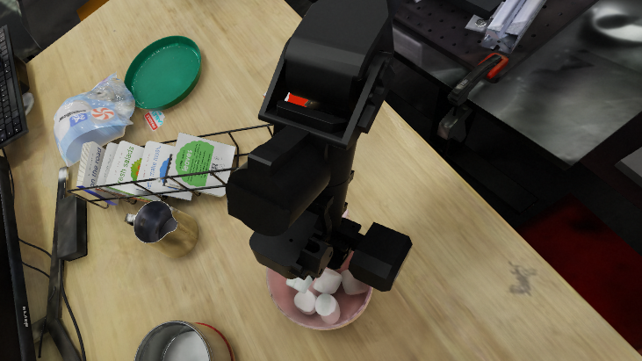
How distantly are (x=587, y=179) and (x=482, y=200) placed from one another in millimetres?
927

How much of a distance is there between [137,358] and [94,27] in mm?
831

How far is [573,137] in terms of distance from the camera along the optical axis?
2.102ft

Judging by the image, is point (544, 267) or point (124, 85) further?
point (124, 85)

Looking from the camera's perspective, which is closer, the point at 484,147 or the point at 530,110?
the point at 530,110

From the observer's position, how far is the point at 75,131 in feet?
2.017

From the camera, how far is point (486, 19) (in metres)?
0.710

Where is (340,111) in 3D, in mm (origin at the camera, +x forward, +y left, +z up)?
(321, -9, 56)

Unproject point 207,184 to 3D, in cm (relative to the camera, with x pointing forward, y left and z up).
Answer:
(59.2, 19.5, -0.6)

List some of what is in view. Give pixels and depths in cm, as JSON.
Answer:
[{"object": "black keyboard", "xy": [3, 87], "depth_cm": 73.0}, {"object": "marshmallow bag", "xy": [109, 123], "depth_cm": 62.4}, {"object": "green plate", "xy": [162, 88], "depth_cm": 72.6}, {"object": "black wire basket", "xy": [121, 198], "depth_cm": 58.6}, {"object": "small steel pitcher", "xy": [179, 241], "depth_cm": 54.4}, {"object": "black rectangular block", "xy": [68, 230], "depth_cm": 59.7}]

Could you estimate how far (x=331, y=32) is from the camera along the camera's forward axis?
277 millimetres

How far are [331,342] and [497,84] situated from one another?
47.7 cm

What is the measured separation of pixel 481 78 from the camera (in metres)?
0.669

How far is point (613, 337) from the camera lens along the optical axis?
49.1cm

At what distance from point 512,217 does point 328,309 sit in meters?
0.973

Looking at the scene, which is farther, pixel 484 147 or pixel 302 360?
pixel 484 147

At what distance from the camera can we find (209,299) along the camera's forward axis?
21.69 inches

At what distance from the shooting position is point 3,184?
0.598 metres
